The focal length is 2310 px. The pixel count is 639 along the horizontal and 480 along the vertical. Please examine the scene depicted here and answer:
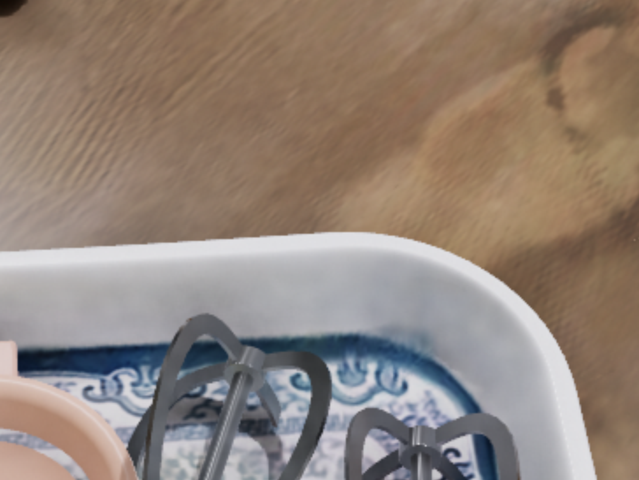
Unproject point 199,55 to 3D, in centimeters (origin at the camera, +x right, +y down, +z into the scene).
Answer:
(-2.7, -4.1, 51.6)

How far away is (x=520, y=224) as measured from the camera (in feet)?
1.607

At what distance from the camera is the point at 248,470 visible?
1.442ft

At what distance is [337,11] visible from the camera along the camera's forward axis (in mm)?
527

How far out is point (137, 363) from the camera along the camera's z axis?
0.453 metres

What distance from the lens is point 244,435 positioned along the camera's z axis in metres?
0.445

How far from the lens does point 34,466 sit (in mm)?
435

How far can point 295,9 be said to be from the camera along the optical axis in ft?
1.728

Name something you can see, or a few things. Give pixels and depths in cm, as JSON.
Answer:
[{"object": "metal whisk", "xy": [413, 449], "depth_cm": 42.8}]

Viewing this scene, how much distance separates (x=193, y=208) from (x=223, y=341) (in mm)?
60

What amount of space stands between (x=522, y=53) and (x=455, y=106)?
23 millimetres

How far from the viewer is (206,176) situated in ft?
1.619

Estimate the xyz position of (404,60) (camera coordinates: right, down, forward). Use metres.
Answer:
(0.019, -0.040, 0.518)
